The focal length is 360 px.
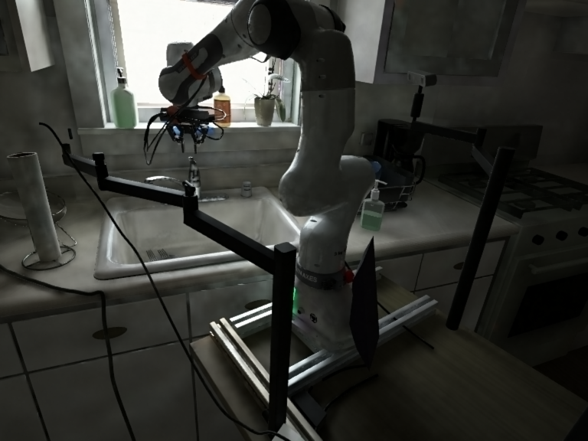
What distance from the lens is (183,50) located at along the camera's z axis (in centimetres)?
100.7

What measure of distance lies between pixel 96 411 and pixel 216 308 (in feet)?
1.473

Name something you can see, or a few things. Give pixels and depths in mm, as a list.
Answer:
- paper towel roll (30, 178): 886 mm
- potted orchid (262, 119): 1489 mm
- dark cord (85, 292): 858 mm
- pump bottle (369, 216): 1261 mm
- pale green soap dispenser (124, 114): 1282 mm

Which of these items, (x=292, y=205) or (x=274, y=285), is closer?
(x=274, y=285)

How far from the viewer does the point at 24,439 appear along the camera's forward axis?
99.2 cm

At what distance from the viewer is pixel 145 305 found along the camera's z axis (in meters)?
0.960

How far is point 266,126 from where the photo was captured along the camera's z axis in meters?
1.509

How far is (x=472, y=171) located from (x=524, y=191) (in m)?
0.345

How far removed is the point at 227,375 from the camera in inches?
30.50

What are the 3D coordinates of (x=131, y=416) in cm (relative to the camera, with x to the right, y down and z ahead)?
(-48.9, 58.9, 109.7)

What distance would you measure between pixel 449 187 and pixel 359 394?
1.277 metres

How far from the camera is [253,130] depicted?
148.9 cm

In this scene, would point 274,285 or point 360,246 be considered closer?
point 274,285

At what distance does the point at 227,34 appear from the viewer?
0.827m

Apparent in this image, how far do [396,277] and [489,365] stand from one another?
46.1 centimetres

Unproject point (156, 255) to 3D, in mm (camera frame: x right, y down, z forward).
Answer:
(-516, 131, 1367)

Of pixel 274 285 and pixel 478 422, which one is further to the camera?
pixel 478 422

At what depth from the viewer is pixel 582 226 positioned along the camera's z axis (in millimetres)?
1539
